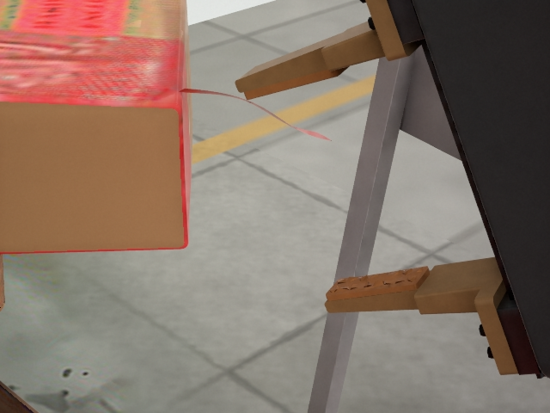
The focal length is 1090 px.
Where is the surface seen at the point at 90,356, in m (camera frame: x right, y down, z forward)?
(-0.316, 0.257, 1.866)

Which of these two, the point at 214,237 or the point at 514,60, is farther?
the point at 214,237

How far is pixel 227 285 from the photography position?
207.7cm

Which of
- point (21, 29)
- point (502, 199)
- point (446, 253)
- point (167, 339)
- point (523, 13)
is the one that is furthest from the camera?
point (446, 253)

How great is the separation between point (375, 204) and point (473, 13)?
615 millimetres

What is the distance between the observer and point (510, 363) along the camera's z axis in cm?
33.1

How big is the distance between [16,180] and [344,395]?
4.836 ft

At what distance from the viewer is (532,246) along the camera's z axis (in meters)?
0.305

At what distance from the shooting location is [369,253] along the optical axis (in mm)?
923

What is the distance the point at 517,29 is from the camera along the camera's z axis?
279mm

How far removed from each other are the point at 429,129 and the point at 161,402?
103.8cm

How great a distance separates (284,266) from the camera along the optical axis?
214.4 cm

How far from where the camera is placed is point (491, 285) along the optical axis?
0.332 metres

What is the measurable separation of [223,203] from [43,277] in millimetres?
457

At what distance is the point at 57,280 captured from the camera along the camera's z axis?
81.31 inches

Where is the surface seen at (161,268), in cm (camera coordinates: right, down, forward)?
(-22.0, 12.1, 211.7)

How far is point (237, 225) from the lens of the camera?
2.274 meters

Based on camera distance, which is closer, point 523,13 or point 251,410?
point 523,13

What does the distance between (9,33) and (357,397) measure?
1.460 metres

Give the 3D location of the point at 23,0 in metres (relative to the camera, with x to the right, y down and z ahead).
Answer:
(-0.101, -0.083, 0.438)

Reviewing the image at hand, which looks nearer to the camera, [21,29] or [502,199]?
[502,199]

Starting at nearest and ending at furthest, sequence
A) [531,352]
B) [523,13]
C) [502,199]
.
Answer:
[523,13] < [502,199] < [531,352]
